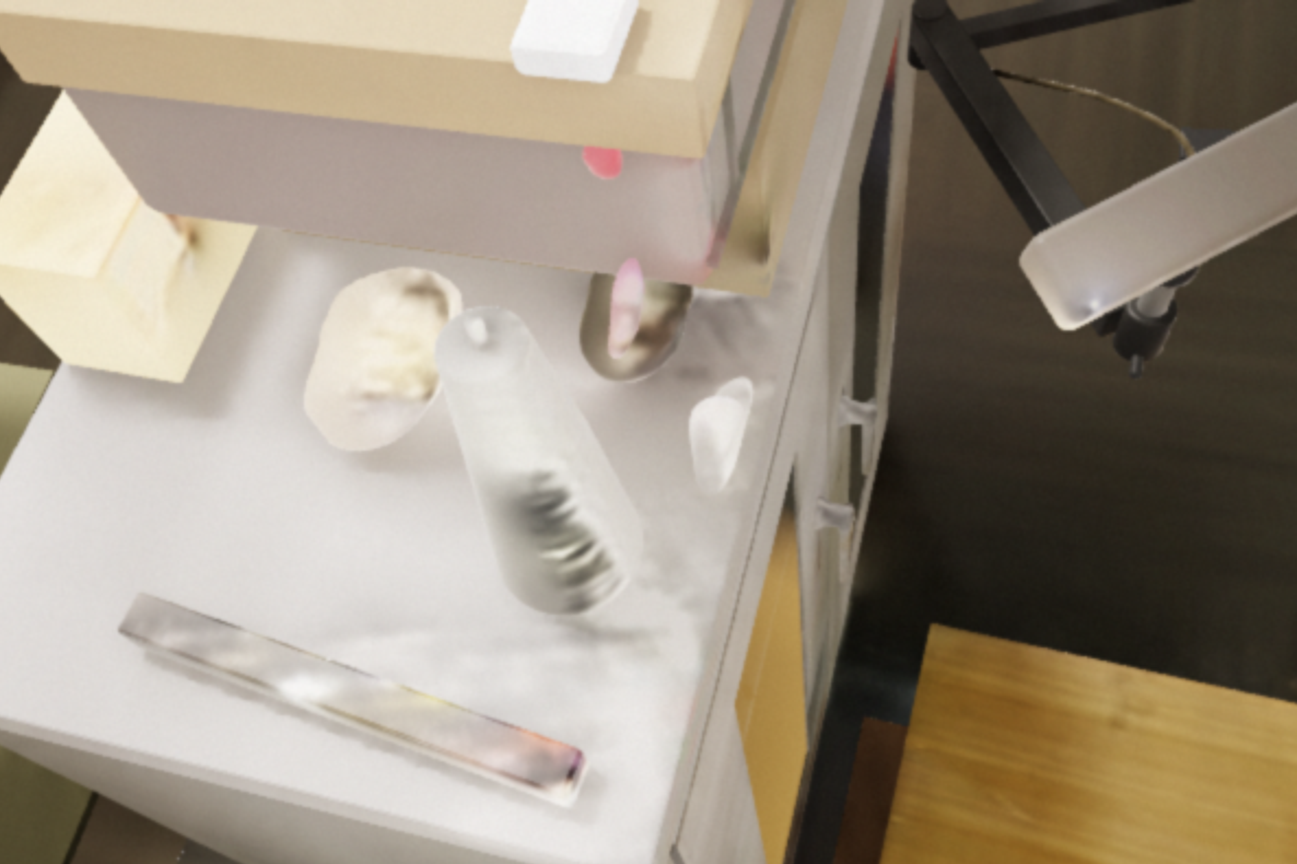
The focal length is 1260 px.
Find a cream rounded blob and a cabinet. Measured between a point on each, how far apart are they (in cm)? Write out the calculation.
Cream rounded blob: at (351, 397), depth ≈ 71.5 cm
Cabinet: at (768, 773), depth ≈ 113.8 cm
Gap across the image ≈ 41.1 cm
Depth gap = 113.8 − 71.5 = 42.3 cm
Straight-line distance = √(gap across the image² + depth gap²) = √(41.1² + 42.3²) = 59.0 cm
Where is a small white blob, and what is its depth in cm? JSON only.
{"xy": [725, 421], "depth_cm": 65.1}
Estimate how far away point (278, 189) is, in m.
0.636
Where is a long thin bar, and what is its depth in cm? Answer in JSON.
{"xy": [543, 762], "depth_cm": 62.2}
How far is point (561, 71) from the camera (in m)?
0.478
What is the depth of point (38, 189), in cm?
73.1
